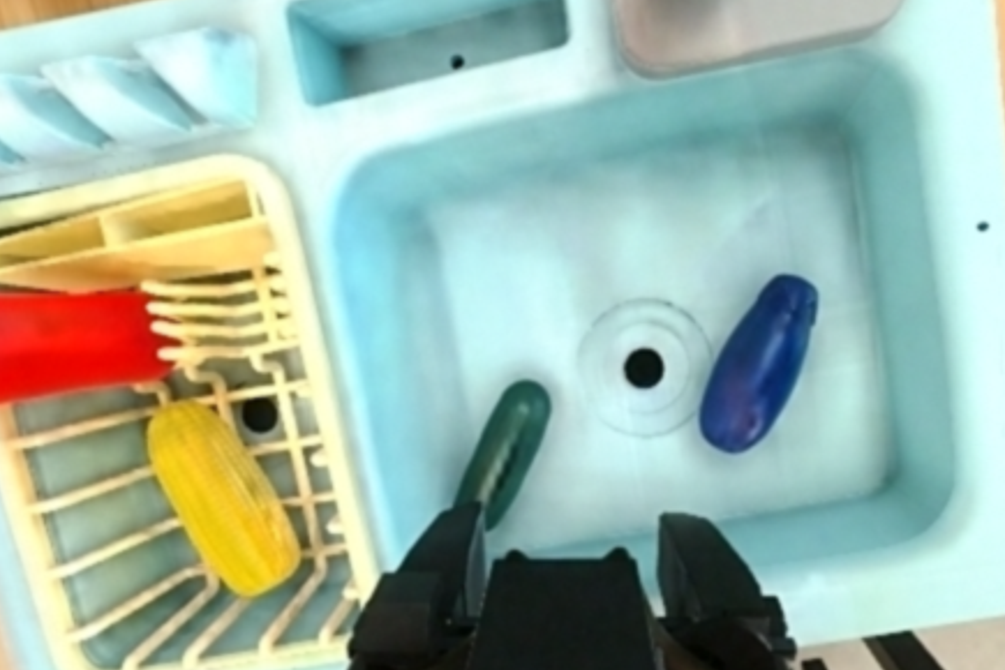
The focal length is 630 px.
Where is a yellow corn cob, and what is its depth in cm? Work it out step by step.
Pixel: (252, 551)
Opposite edges: (167, 406), (274, 585)
Size in pixels = √((274 - 167)² + (585 - 406)²) = 209 px
Real size ≈ 8.4 cm
Distance = focal length · real size / size in pixels = 630 · 8.4 / 209 = 25.3 cm
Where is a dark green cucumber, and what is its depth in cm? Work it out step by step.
Pixel: (504, 463)
Opposite edges: (478, 442), (531, 466)
Size in pixels = √((531 - 478)² + (466 - 442)²) = 58 px
Real size ≈ 2.4 cm
Distance = focal length · real size / size in pixels = 630 · 2.4 / 58 = 26.1 cm
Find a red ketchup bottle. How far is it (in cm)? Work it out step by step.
Pixel: (49, 340)
Opposite edges: (27, 293), (44, 396)
Size in pixels = √((44 - 27)² + (396 - 293)²) = 104 px
Real size ≈ 3.4 cm
Distance = focal length · real size / size in pixels = 630 · 3.4 / 104 = 20.6 cm
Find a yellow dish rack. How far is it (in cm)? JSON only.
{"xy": [220, 204], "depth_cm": 23.3}
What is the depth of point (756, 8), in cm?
19.3
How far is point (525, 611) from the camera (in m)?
0.10
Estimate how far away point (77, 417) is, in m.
0.26
